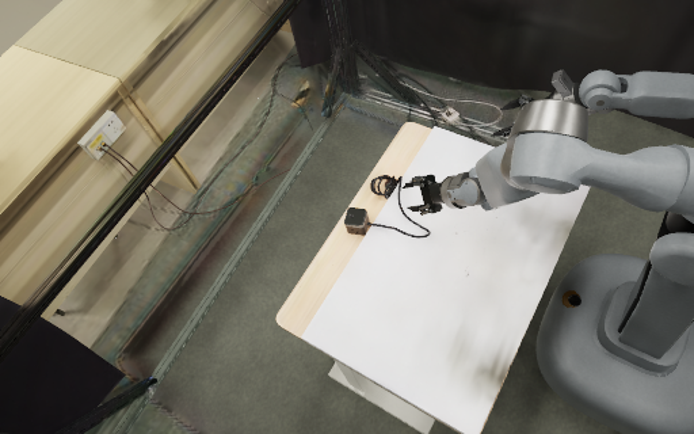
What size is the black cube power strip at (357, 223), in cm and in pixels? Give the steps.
Actual size ≈ 7.8 cm
Opposite edges: (357, 207), (357, 234)
Apparent size = 234 - 207 = 27 px
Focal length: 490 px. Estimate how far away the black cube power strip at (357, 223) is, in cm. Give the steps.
Distance = focal length × actual size / apparent size = 490 × 7.8 / 27 = 141.6 cm
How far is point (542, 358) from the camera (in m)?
1.647
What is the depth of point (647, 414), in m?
1.448
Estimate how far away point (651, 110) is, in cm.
118.3
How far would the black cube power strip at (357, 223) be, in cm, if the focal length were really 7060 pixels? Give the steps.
Distance = focal length × actual size / apparent size = 7060 × 7.8 / 27 = 2039.6 cm
